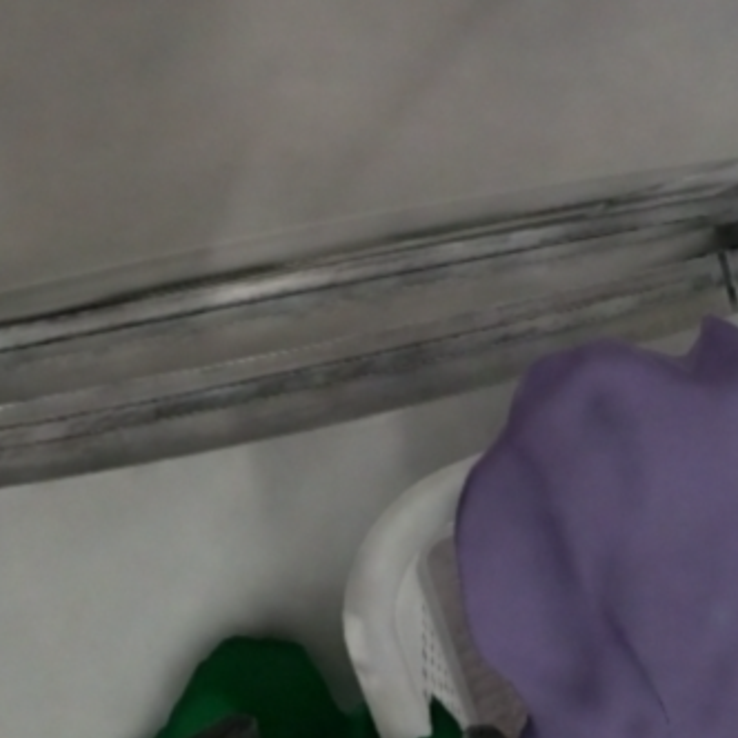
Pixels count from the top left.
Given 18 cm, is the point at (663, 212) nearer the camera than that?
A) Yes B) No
B) No
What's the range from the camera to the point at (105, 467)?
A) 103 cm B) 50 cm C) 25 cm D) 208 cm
C) 25 cm
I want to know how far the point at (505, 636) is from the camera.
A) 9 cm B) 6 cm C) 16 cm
C) 16 cm
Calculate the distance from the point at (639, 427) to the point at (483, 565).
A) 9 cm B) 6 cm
B) 6 cm
